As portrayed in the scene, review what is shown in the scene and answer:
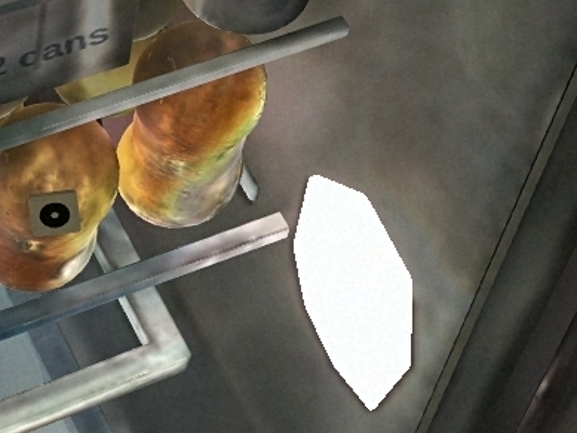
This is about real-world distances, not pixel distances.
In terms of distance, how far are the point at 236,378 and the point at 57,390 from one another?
94mm

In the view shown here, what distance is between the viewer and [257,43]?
3.098 ft

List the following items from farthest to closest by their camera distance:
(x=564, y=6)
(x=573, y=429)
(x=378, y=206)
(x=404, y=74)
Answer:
1. (x=378, y=206)
2. (x=404, y=74)
3. (x=573, y=429)
4. (x=564, y=6)

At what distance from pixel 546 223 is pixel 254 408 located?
1.106ft

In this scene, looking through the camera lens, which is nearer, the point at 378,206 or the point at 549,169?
the point at 549,169

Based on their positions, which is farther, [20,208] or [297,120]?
[297,120]

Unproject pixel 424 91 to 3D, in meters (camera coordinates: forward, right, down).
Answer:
(0.928, 0.053, -0.049)

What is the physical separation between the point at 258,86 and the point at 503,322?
144 mm

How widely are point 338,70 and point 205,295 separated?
0.271m

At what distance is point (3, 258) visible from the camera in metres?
1.023

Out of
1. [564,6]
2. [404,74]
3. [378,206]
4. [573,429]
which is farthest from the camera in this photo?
[378,206]

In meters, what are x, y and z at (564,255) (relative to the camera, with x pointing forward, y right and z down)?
(0.964, 0.112, 0.016)

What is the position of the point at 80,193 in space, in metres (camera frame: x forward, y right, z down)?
(0.974, -0.086, -0.009)

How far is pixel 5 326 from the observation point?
1050mm

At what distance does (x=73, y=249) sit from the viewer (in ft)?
3.333

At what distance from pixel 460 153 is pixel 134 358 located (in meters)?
0.384

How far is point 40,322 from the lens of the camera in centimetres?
105.8

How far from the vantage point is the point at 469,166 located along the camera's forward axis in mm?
911

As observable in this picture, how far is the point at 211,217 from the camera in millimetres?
1077

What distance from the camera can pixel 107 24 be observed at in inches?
35.38

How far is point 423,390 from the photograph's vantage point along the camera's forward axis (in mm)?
1022

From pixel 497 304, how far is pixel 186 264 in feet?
0.564

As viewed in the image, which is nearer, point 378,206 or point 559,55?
point 559,55
